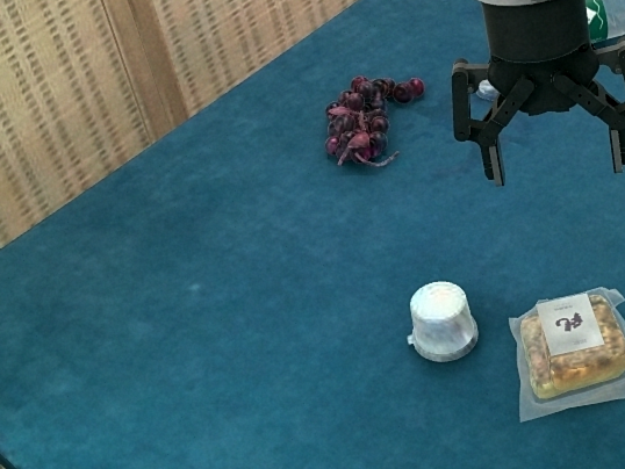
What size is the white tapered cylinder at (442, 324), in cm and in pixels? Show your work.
Physical size ≈ 6.1 cm
Opposite edges: (432, 283), (449, 352)
Apparent size = √((449 − 432)² + (352 − 283)²) = 71 px
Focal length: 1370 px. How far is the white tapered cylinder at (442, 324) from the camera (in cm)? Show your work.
Distance from the camera = focal length × physical size / apparent size = 1370 × 6.1 / 71 = 117.7 cm
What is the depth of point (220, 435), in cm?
114.8
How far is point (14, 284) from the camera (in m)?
1.34
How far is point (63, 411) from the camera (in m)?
1.20
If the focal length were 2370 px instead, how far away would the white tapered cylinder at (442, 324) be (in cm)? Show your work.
Distance from the camera = focal length × physical size / apparent size = 2370 × 6.1 / 71 = 203.6 cm
